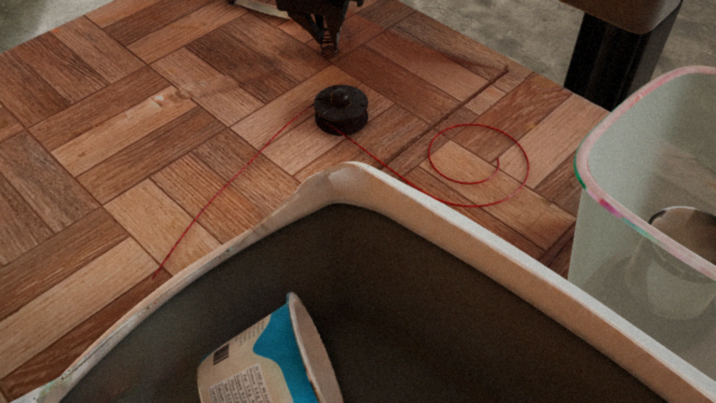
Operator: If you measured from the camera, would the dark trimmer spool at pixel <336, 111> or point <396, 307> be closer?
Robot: point <396, 307>
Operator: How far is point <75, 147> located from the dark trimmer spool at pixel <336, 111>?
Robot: 268 millimetres
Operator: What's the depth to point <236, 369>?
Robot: 405 millimetres
